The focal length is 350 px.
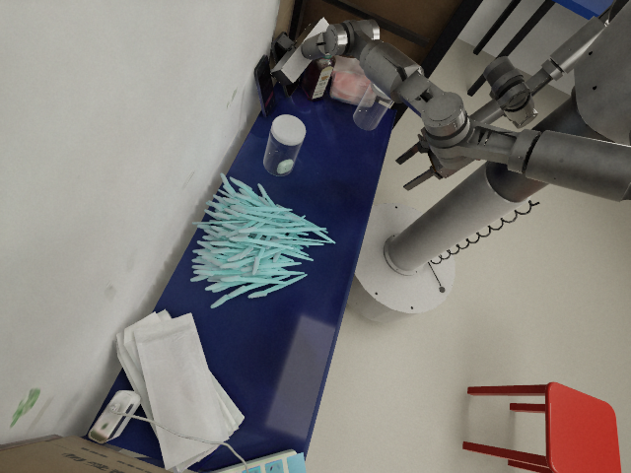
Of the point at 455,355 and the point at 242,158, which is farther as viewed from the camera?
the point at 455,355

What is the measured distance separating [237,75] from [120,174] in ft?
1.402

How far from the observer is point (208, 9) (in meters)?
0.499

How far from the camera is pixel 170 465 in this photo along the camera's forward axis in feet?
1.901

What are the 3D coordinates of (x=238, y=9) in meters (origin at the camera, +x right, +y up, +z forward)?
(-0.134, 0.394, 0.612)

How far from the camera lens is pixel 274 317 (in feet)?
2.603

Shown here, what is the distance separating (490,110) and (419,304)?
84.1cm

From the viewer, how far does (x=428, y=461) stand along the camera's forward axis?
57.87 inches

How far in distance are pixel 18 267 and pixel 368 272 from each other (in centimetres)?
122.3

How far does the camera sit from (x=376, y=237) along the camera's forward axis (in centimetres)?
151.8

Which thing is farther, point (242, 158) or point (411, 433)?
point (411, 433)

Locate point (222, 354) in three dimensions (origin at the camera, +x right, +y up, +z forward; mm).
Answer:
(-194, -245, 734)

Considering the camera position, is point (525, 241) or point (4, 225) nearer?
point (4, 225)

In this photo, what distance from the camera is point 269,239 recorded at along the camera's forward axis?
2.754 ft

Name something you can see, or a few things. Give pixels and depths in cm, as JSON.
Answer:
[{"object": "white sleeve", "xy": [171, 366], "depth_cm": 64.9}]

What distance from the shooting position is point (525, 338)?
72.70 inches

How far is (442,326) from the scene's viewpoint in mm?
1739

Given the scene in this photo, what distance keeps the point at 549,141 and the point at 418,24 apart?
0.667 metres
